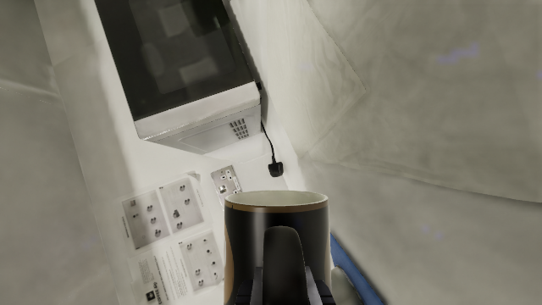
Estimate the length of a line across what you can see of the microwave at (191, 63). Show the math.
True span ≈ 23.4 cm
Edges: (122, 86), (240, 47)
Span in the image = √((240 - 122)² + (86 - 47)²) = 124 px
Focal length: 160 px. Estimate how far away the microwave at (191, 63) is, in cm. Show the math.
Distance from the camera = focal length × true span / span in the image = 160 × 23.4 / 124 = 30.2 cm
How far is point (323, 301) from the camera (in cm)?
6.7
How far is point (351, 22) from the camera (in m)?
0.079
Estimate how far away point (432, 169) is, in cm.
6.8
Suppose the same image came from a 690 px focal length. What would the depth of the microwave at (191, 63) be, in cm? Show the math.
Distance from the camera = focal length × true span / span in the image = 690 × 23.4 / 124 = 130.2 cm
